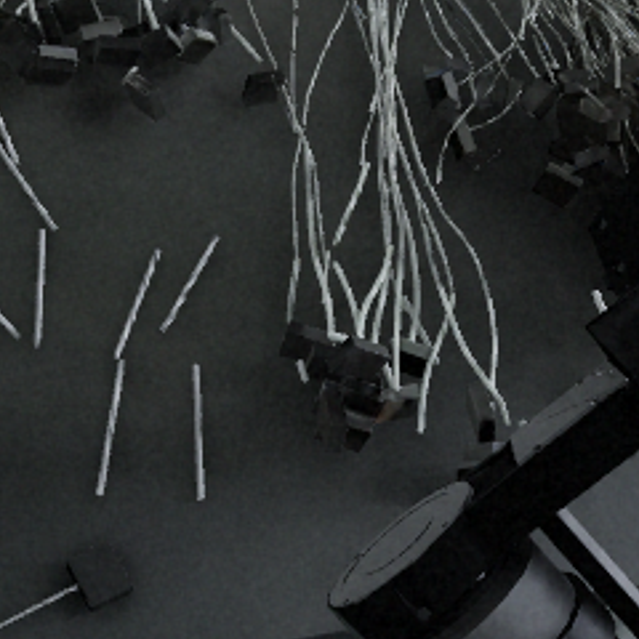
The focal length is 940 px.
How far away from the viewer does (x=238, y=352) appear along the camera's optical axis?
1.959ft

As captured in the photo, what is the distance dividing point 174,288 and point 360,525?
197 mm

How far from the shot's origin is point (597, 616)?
35.0 cm

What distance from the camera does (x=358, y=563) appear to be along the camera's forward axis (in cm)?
39.3

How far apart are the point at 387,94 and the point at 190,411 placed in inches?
13.14

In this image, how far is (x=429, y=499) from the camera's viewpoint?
39.4cm

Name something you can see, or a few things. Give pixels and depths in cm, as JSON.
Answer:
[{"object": "dark connector", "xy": [105, 581], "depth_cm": 47.0}]

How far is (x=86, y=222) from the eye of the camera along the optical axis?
0.627 metres

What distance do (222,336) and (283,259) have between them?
8.4 cm

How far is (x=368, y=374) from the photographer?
56.2 cm

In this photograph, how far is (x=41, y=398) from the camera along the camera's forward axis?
537 mm

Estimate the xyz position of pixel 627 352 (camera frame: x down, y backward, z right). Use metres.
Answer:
(0.012, -0.331, 0.105)

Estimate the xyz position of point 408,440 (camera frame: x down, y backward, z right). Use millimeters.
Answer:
(77, -593, 56)

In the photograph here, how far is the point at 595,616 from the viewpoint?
13.73 inches
